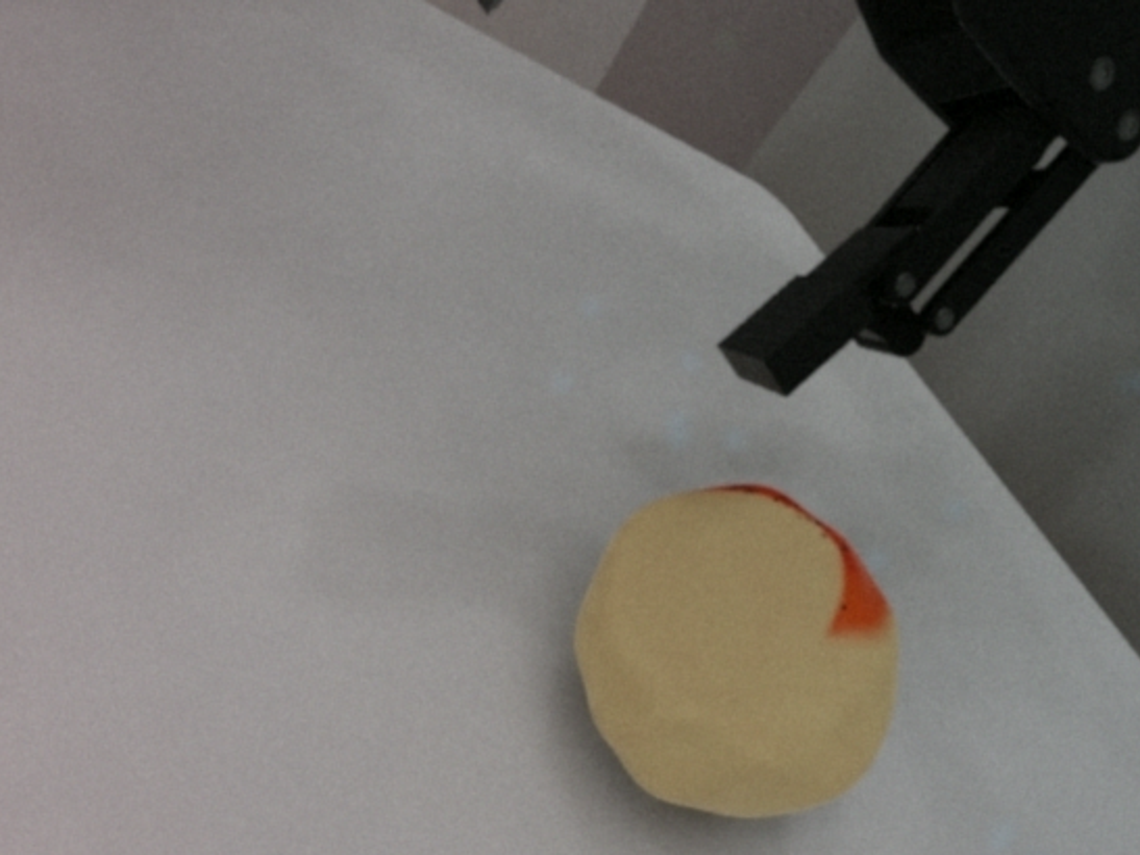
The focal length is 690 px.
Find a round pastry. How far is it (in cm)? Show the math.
Location: (680, 614)
Edges: (737, 483), (737, 816)
Apparent size = 816 - 483 = 333 px
Actual size ≈ 5.5 cm
Distance from the camera = focal length × actual size / apparent size = 690 × 5.5 / 333 = 11.4 cm
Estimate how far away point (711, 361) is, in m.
0.267
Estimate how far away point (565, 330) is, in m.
0.216
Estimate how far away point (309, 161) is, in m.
0.190
